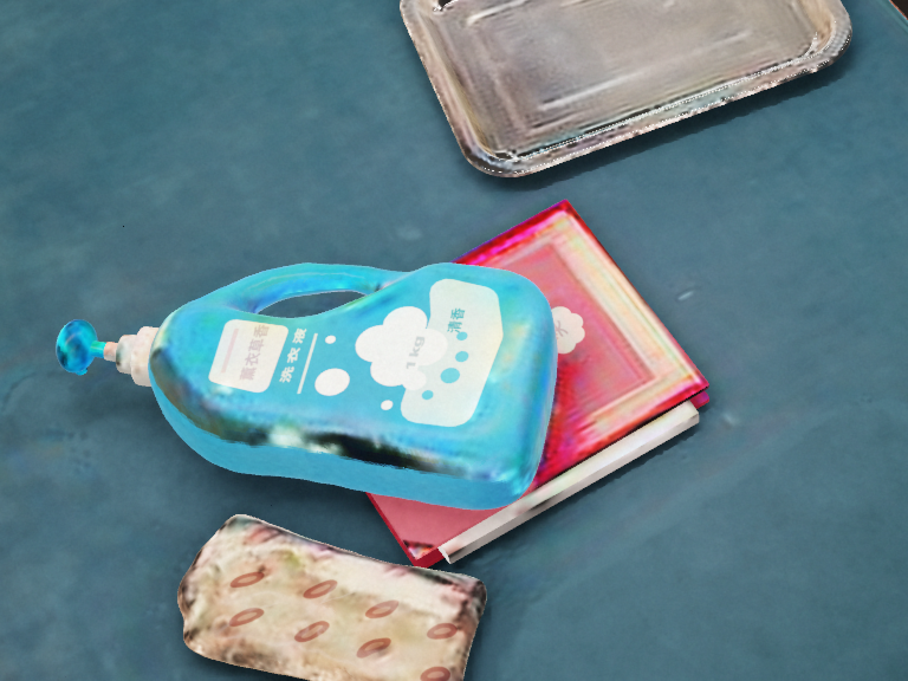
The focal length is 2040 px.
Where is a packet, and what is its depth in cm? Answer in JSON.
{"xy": [287, 605], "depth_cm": 110.7}
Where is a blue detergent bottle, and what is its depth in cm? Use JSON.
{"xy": [440, 430], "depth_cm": 108.5}
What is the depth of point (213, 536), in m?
1.150
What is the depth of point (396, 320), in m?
1.126
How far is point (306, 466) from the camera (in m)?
1.120
